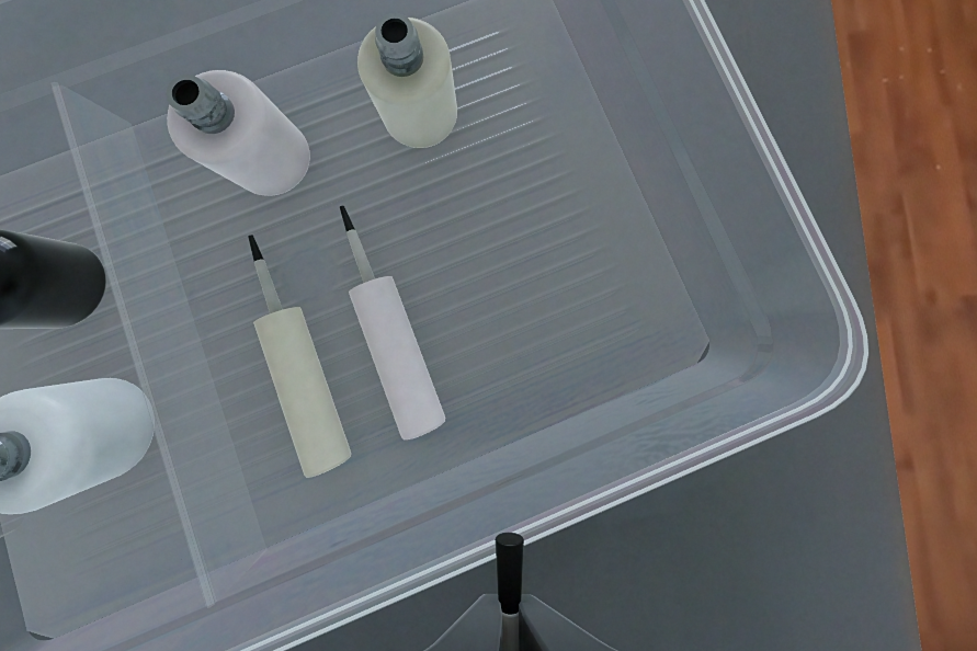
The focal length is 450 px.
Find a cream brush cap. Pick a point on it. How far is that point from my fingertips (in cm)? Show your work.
Where the fingertips would meet: pixel (507, 637), depth: about 7.4 cm
Cream brush cap: pixel (294, 389), depth: about 14.6 cm
Ahead = object depth - fingertip depth = 14.6 - 7.4 = 7.2 cm
Right of the fingertips: about -6.7 cm
Down from the fingertips: about -2.1 cm
Distance = sqrt(ahead^2 + right^2 + down^2) = sqrt(7.2^2 + (-6.7)^2 + (-2.1)^2) = 10.1 cm
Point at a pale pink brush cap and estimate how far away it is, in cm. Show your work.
Pixel: (406, 372)
Edge pixels: (342, 204), (425, 433)
Apparent size = sqrt((425 - 342)^2 + (433 - 204)^2) = 244 px
Physical size: about 8.5 cm
Distance = focal length * physical size / apparent size = 450 * 8.5 / 244 = 15.7 cm
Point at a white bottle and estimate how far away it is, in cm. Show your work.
Pixel: (38, 467)
Edge pixels: (20, 390), (64, 498)
Apparent size = sqrt((64 - 20)^2 + (498 - 390)^2) = 117 px
Physical size: about 3.4 cm
Distance = focal length * physical size / apparent size = 450 * 3.4 / 117 = 13.1 cm
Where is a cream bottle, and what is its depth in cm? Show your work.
Pixel: (416, 66)
Edge pixels: (371, 99), (450, 59)
Apparent size = sqrt((450 - 371)^2 + (99 - 59)^2) = 89 px
Physical size: about 2.8 cm
Distance = focal length * physical size / apparent size = 450 * 2.8 / 89 = 14.2 cm
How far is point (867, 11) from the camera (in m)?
0.981
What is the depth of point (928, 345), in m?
0.888
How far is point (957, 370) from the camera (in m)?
0.882
